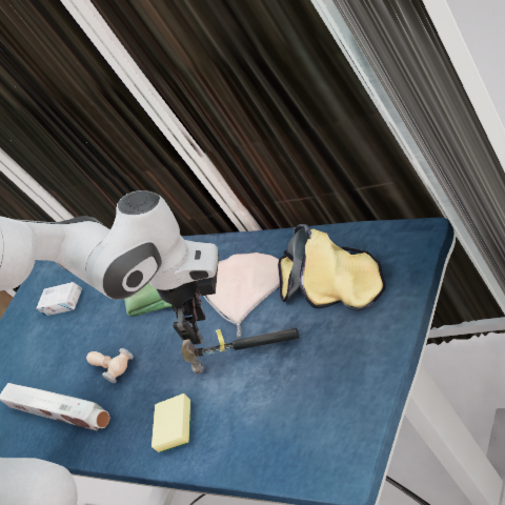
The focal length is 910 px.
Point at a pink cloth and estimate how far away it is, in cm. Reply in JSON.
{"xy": [257, 276], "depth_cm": 187.0}
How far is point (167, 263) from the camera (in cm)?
153.8
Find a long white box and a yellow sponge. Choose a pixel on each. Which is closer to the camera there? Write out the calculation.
Long white box: pixel (57, 411), depth: about 188.3 cm
Yellow sponge: pixel (175, 431), depth: about 169.6 cm
Compare the depths: 169.6 < 188.3
Closer to the camera: yellow sponge
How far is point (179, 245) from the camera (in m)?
1.544
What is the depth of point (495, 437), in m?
2.163
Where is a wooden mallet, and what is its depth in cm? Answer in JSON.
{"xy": [118, 367], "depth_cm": 190.0}
